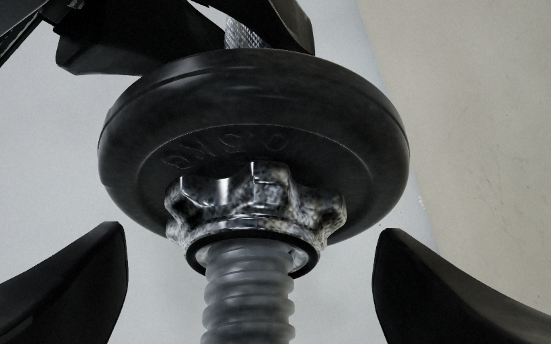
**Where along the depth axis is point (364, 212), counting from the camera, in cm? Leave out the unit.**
14.0

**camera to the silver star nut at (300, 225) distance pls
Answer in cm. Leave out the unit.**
11.2

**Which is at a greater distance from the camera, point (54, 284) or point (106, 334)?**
point (106, 334)

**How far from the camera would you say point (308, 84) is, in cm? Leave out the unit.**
9.9

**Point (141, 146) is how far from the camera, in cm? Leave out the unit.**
10.9

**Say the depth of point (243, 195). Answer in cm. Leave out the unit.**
10.7

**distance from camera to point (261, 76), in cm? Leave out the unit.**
9.7

